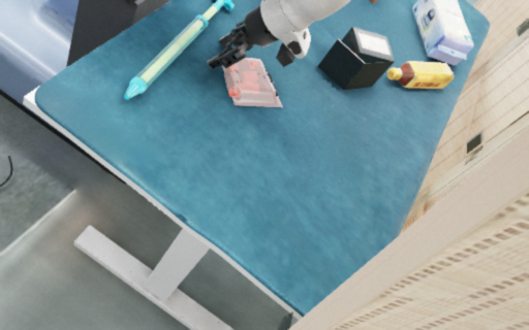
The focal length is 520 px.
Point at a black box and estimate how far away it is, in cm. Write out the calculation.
Location: (348, 65)
Edge pixels: (336, 83), (380, 35)
Span in pixels = √((380 - 336)² + (83 - 35)²) = 65 px
Actual span ≈ 16.3 cm
Distance = focal length × actual span / span in pixels = 520 × 16.3 / 65 = 130.4 cm
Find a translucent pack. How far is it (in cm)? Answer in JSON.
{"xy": [243, 74], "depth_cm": 109.8}
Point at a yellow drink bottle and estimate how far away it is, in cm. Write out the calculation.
Location: (410, 78)
Edge pixels: (425, 87), (426, 62)
Span in pixels = √((426 - 425)² + (87 - 62)²) = 25 px
Actual span ≈ 6.6 cm
Distance = focal length × actual span / span in pixels = 520 × 6.6 / 25 = 137.3 cm
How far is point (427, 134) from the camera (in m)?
1.291
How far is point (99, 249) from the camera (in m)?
1.531
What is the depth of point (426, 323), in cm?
62.1
